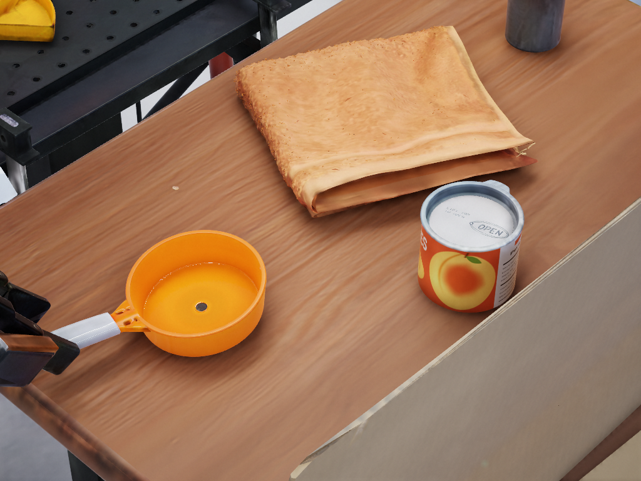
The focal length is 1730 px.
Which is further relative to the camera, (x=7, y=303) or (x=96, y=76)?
(x=96, y=76)

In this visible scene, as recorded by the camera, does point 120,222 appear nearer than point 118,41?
Yes

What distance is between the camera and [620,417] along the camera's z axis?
47.41 inches

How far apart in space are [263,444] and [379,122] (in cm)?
28.2

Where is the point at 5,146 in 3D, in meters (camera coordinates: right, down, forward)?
(-0.232, -0.069, 1.269)

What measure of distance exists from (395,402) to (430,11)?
0.570 m

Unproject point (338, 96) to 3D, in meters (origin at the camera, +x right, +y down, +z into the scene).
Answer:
(0.013, -0.104, 1.243)

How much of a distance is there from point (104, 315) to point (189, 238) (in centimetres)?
8.5

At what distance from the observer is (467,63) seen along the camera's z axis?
126.4 cm

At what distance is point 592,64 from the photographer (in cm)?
130.9

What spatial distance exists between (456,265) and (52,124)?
392mm

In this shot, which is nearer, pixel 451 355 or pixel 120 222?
pixel 451 355

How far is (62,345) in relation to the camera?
1031 mm

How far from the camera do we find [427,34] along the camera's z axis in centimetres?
129.3

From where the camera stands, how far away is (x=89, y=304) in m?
1.120

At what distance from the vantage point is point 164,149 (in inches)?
48.60

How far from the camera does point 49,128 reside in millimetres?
1324
